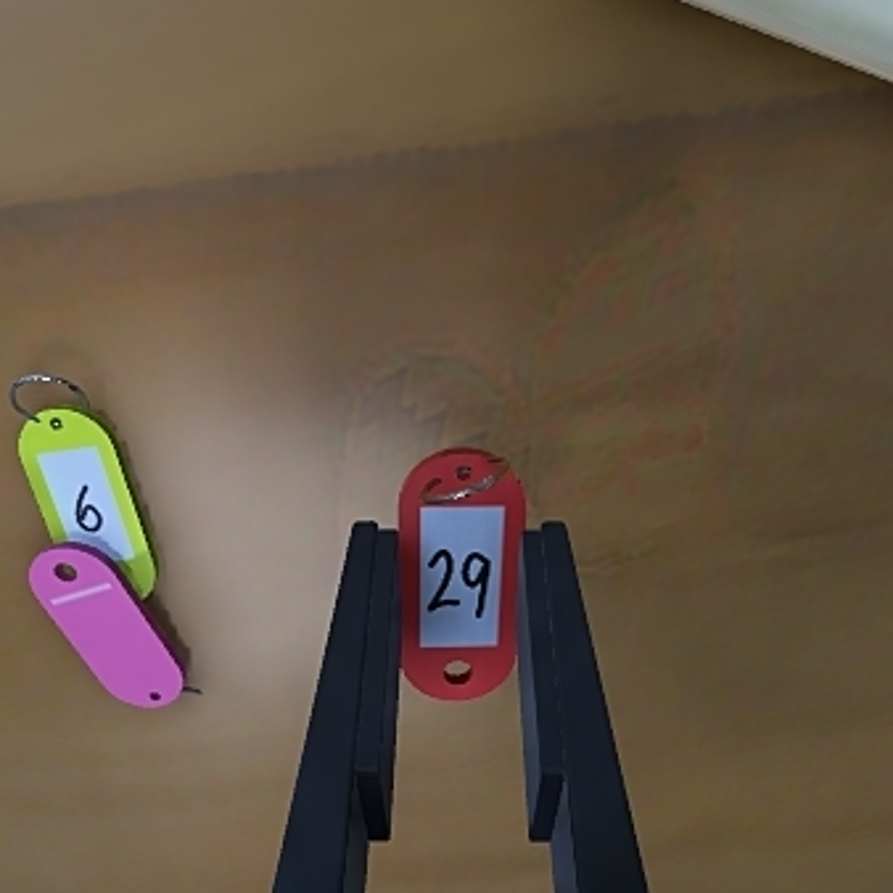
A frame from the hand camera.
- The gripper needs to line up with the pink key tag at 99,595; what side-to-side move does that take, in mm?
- 83 mm to the left
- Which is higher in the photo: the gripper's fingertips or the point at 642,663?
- the gripper's fingertips
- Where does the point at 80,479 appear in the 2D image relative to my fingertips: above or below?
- above
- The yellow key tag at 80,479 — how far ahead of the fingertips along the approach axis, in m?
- 0.039 m
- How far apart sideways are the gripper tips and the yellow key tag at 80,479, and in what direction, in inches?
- 3.3 in to the left
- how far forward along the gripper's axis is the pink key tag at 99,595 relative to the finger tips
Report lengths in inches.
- 1.0 in
